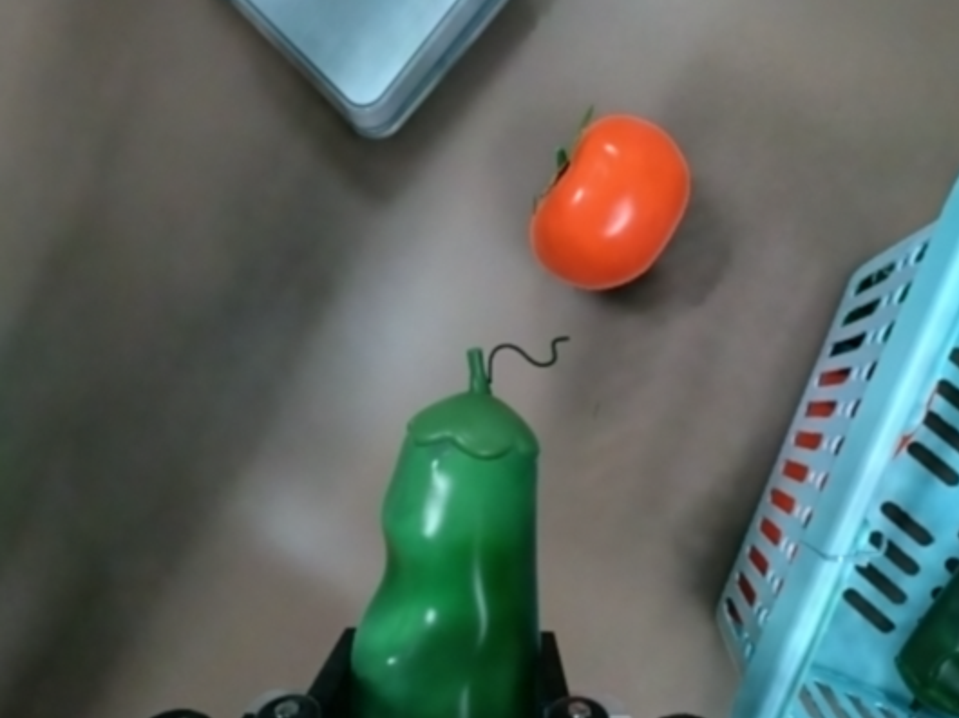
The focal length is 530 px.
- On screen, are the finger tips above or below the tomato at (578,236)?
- below
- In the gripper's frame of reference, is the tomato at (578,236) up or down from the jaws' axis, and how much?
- up: 15.3 centimetres
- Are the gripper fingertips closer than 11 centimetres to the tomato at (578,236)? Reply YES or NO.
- NO
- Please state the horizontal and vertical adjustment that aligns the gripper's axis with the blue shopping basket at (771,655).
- right: 10.7 centimetres; down: 1.1 centimetres
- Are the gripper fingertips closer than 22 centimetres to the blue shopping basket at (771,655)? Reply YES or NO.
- YES
